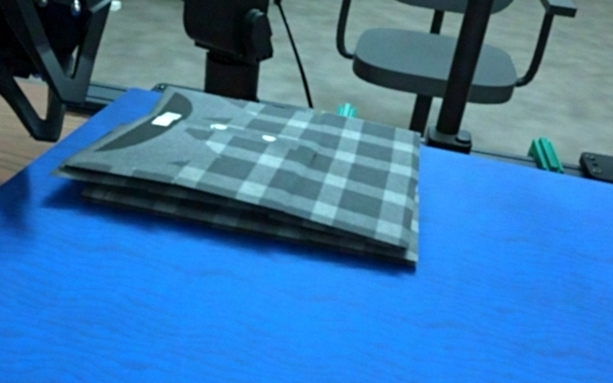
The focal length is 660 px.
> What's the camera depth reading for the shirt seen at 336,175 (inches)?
17.5 inches
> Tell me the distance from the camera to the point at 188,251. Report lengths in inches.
15.0 inches
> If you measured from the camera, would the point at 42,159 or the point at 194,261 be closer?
the point at 194,261
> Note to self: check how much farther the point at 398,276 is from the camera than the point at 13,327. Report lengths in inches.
3.2 inches
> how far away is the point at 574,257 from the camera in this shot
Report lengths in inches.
17.0 inches
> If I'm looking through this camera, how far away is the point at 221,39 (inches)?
27.5 inches
